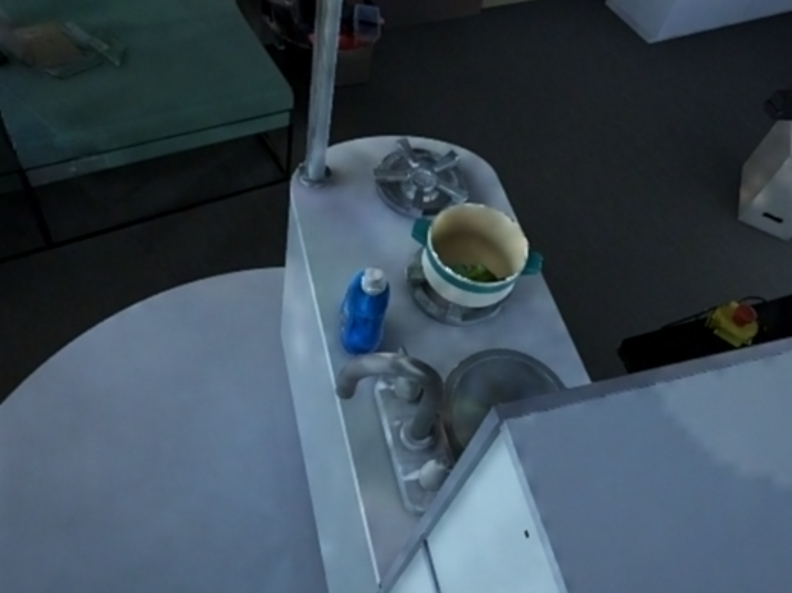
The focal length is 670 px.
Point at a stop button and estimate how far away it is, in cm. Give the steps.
Pixel: (737, 326)
Edges: (709, 313), (753, 335)
Apparent span = sqrt((753 - 709)^2 + (335 - 313)^2) = 49 px
True span ≈ 9.1 cm
Distance = focal length * true span / apparent span = 670 * 9.1 / 49 = 124.4 cm
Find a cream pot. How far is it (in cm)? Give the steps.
Pixel: (445, 246)
Edges: (460, 203), (496, 302)
Apparent span = sqrt((496 - 460)^2 + (302 - 203)^2) = 105 px
True span ≈ 13.2 cm
Distance = focal length * true span / apparent span = 670 * 13.2 / 105 = 84.2 cm
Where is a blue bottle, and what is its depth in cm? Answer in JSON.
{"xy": [360, 304], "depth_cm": 69.9}
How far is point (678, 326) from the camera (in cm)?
132.5
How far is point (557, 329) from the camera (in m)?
0.86
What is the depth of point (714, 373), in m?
0.40
